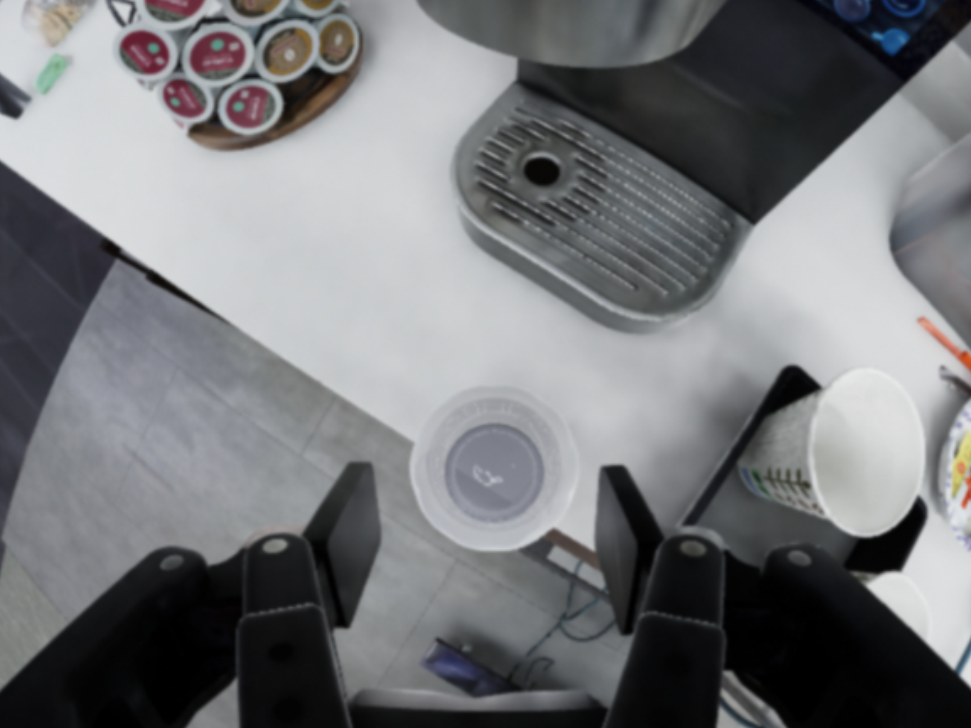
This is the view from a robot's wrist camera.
Question: Is the paper cup @ (857, 462) leftward or rightward of the gripper?
Answer: Hmm, right.

Question: Straight-line distance, gripper fingertips to the drip tray @ (678, 256)?
Answer: Something like 9.8 inches.

Question: What's the left-right separation from the fingertips to the spot at pixel (243, 130)?
Answer: Approximately 7.7 inches left.

Question: Relative to the hand, does the spot at pixel (756, 152) fall on the left or right?
Answer: Right.

Question: how far ahead along the gripper direction is the paper cup @ (857, 462)
Answer: Around 5.2 inches forward.

Question: Determine if the end effector, advanced 7 inches along its pointing direction, would still be short of the spot at pixel (243, 130).
Answer: Yes.

Question: What's the approach-axis offset to the spot at pixel (756, 152) from the fingertips?
Answer: 7.0 inches ahead.

